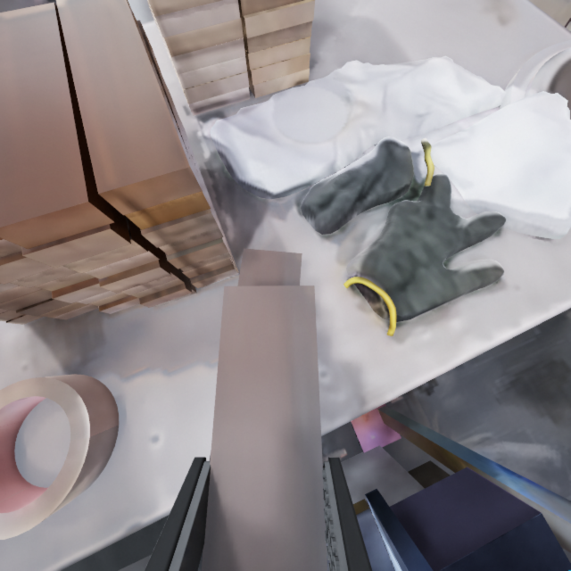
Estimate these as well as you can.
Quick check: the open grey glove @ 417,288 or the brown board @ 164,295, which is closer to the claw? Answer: the brown board
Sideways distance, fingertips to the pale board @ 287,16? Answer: right 10mm
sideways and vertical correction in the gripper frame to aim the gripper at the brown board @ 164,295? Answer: left 110mm / up 30mm
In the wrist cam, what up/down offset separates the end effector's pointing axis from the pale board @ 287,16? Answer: up 336mm
